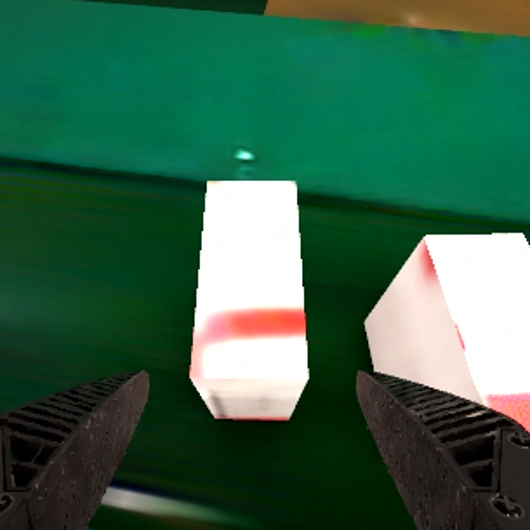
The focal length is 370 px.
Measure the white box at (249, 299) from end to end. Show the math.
Physical size ~ 17.0 cm
Edges: (249, 180), (249, 418)
Size in the image = 418 - 180 = 238 px
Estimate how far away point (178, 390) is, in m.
0.32
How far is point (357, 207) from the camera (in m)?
0.41
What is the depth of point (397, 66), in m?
0.53
